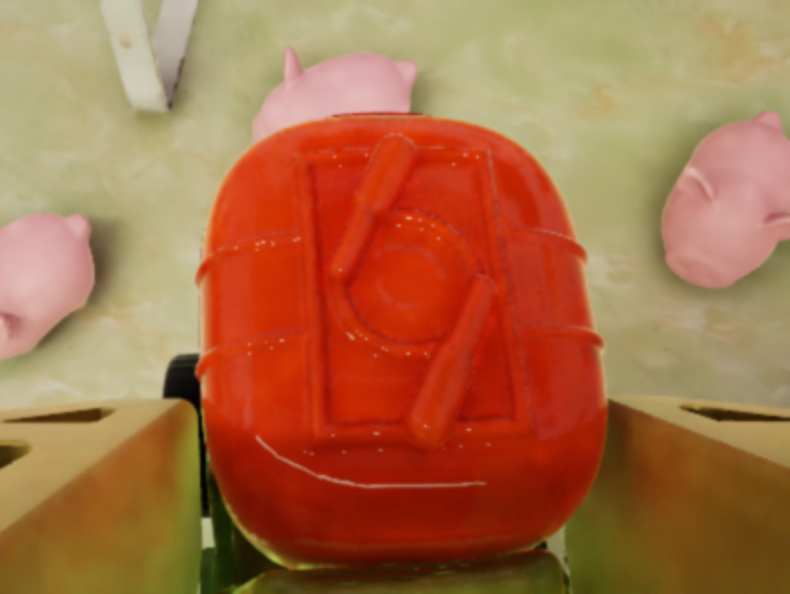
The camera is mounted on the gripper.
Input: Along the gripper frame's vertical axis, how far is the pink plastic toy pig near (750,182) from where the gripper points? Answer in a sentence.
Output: The gripper's vertical error to the pink plastic toy pig near (750,182), expressed in its own frame, is 3.1 centimeters down.
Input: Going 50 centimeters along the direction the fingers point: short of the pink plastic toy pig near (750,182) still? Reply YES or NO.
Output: NO
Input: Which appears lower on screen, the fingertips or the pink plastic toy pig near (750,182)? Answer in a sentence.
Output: In the image, the fingertips appear lower than the pink plastic toy pig near (750,182).
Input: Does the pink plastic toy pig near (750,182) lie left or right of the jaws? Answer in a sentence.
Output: Relative to the end effector, the pink plastic toy pig near (750,182) falls on the right.
